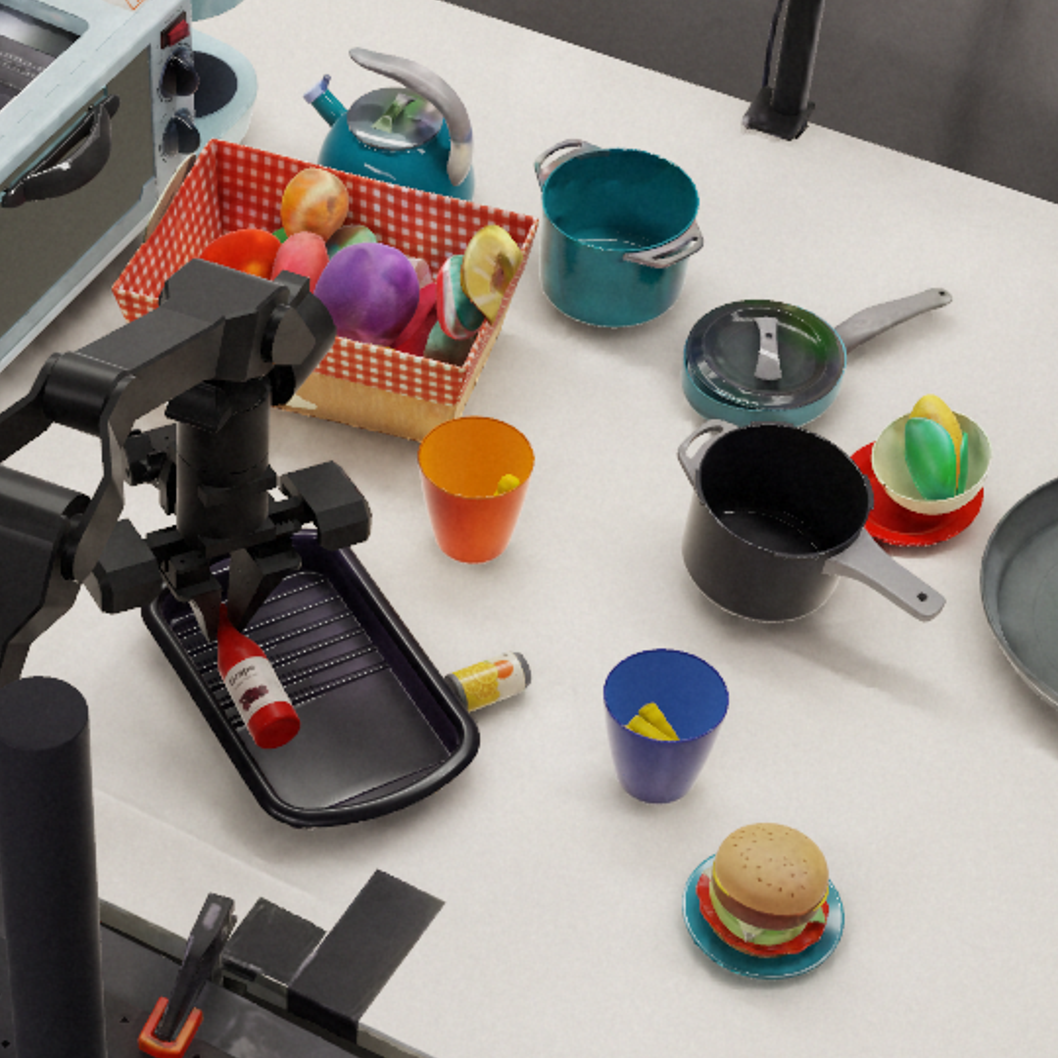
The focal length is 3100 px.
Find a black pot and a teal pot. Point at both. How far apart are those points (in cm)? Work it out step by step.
Black pot: at (753, 510), depth ≈ 212.5 cm
Teal pot: at (637, 218), depth ≈ 231.3 cm
Difference in the image plane ≈ 23.6 cm
Depth difference = 231.3 - 212.5 = 18.8 cm
Straight-line distance = √(difference in the image plane² + depth difference²) = √(23.6² + 18.8²) = 30.2 cm
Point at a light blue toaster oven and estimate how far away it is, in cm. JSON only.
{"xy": [100, 147], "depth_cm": 213.9}
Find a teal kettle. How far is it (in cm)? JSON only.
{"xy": [455, 138], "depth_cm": 228.0}
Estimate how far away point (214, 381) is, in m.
1.853
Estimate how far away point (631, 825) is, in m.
1.970
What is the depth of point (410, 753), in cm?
201.3
